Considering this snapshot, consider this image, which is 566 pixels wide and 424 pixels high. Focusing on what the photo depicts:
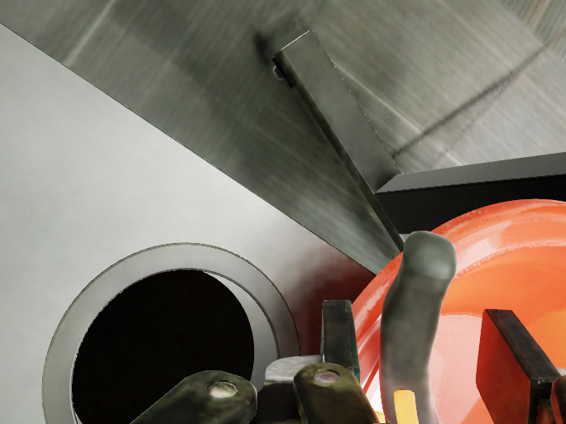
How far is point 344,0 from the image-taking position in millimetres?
1056

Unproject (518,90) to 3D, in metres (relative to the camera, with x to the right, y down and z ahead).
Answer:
(0.419, -0.217, 1.189)

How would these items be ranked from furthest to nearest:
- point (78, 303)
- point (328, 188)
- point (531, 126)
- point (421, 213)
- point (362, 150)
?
point (531, 126) → point (328, 188) → point (362, 150) → point (421, 213) → point (78, 303)

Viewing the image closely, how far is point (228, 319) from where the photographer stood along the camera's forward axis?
1.067 ft

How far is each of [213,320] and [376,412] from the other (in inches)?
4.55

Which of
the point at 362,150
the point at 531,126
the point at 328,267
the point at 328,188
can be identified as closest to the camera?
the point at 328,267

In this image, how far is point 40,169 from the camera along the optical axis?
0.201m

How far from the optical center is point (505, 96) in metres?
1.177

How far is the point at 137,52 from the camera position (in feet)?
3.058

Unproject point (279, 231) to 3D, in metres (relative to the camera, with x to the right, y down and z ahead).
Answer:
(-0.001, 0.007, 0.231)

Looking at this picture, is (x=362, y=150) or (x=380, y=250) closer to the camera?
(x=362, y=150)

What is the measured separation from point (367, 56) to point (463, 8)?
0.213m

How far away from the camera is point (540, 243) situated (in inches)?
8.17

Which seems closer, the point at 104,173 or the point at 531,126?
the point at 104,173

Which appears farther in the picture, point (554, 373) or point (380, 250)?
point (380, 250)

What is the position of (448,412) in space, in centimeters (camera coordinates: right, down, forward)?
(6.3, 7.6, 25.5)

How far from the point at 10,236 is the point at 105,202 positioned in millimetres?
29

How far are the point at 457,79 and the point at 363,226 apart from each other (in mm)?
309

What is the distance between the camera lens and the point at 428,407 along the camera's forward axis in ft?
0.578

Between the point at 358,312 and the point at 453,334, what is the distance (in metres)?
0.085

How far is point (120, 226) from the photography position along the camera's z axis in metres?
0.210

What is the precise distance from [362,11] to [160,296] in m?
0.856

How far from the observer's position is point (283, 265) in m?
0.231
